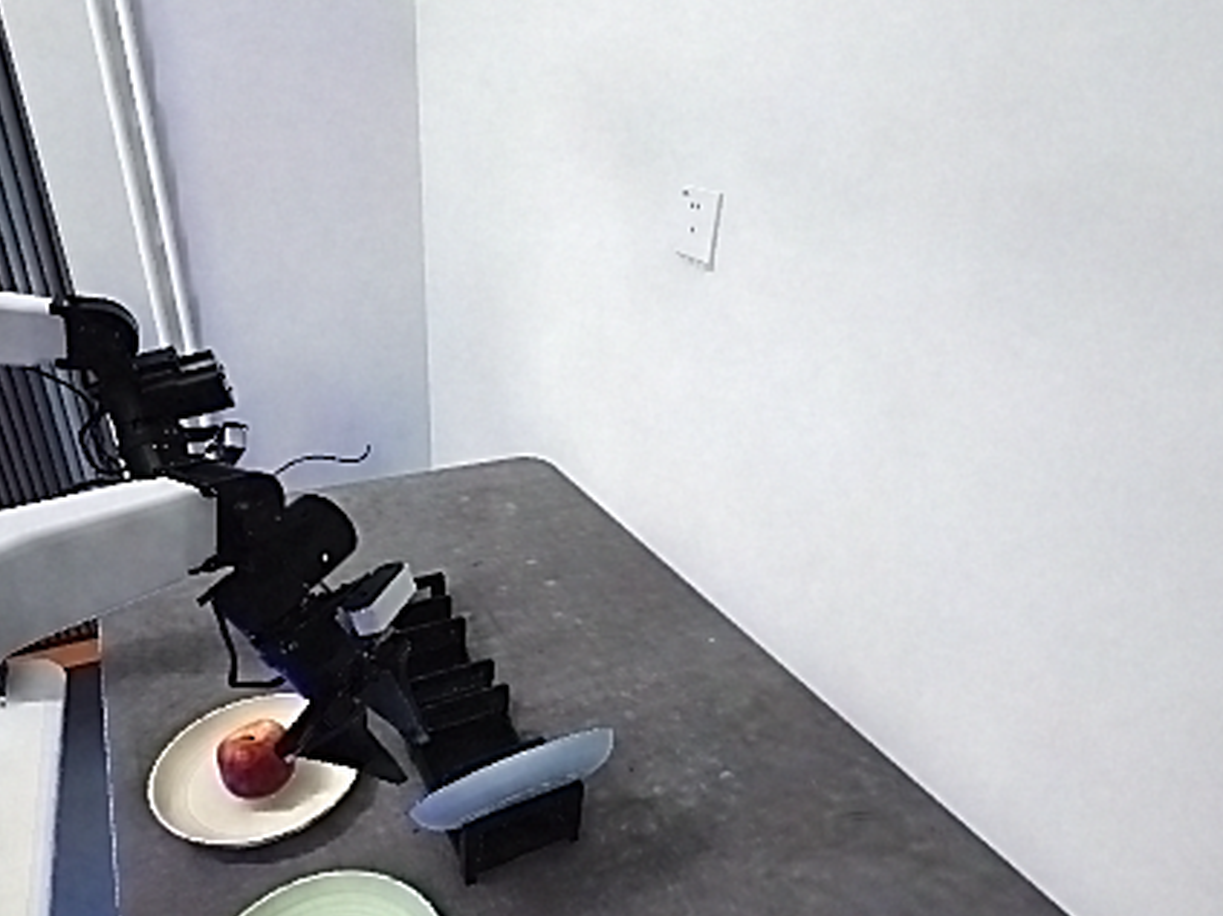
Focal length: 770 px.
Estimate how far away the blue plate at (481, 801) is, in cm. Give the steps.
Physical span: about 18.2 cm
Edge pixels: (414, 820), (612, 741)
Span in pixels = sqrt((612 - 414)^2 + (820 - 741)^2) = 213 px
Depth = focal length * physical span / span in pixels = 770 * 18.2 / 213 = 65.8 cm
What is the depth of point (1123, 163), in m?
0.574
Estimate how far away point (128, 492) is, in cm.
44.9
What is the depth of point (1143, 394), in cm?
59.4
